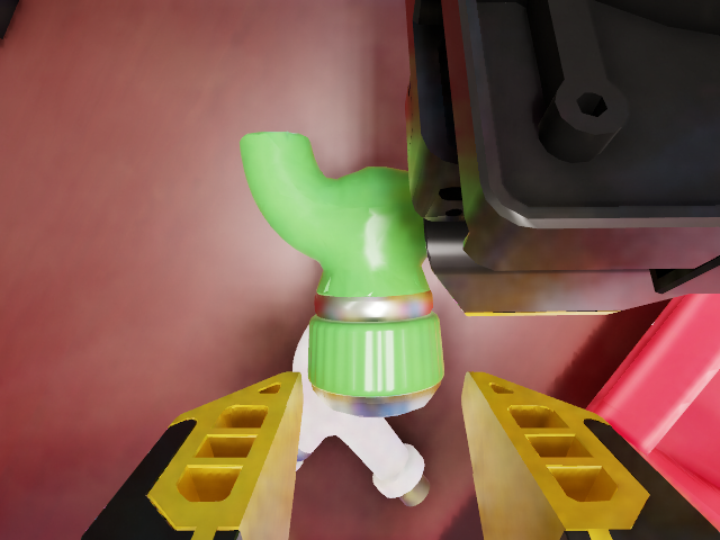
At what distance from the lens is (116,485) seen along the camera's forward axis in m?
0.26

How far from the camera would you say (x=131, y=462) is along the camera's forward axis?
0.25m

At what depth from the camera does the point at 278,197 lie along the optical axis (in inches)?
5.07

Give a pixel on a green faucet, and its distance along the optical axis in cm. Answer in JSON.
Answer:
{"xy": [381, 360], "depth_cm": 12.2}

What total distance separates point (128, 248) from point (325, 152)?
0.11 meters

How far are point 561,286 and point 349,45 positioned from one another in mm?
170

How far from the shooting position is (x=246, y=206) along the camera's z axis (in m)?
0.23

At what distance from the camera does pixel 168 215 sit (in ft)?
0.75

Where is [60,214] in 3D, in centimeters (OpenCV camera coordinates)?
(-14.7, -2.7, 22.9)

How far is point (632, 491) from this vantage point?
0.282 feet

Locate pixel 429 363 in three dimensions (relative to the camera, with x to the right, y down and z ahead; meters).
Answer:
(0.019, 0.026, 0.128)

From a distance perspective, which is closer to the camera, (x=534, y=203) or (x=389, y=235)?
(x=534, y=203)

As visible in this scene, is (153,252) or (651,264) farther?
(153,252)

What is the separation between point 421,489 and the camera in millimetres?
232

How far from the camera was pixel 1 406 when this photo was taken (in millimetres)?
249

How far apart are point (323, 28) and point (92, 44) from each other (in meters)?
0.11

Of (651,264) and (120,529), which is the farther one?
(120,529)

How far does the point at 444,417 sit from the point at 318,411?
7.3 cm
